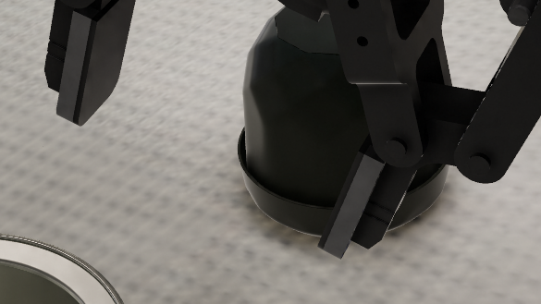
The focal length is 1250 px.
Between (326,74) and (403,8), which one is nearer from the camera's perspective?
(403,8)

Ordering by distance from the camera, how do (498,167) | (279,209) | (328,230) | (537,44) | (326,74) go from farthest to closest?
(279,209) → (326,74) → (328,230) → (498,167) → (537,44)

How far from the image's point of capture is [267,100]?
44.2 cm

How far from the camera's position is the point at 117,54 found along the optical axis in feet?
1.069

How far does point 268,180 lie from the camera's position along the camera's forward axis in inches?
18.13

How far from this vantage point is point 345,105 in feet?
1.407

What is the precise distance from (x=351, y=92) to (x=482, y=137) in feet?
0.524

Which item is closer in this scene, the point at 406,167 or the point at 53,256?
the point at 406,167

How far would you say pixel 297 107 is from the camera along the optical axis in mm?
434

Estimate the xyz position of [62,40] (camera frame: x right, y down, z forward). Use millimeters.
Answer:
(-52, -28, 311)

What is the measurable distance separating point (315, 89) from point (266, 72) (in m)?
0.021

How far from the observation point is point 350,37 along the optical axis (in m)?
0.263

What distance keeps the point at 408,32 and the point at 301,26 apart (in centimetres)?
17.6

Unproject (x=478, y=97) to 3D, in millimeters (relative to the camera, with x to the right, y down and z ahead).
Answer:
(47, -12, 285)

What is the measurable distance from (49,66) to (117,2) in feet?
0.091

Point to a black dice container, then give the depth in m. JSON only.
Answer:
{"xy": [266, 201], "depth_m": 0.463}

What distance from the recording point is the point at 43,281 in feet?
1.296

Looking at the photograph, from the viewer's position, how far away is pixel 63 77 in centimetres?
31.3
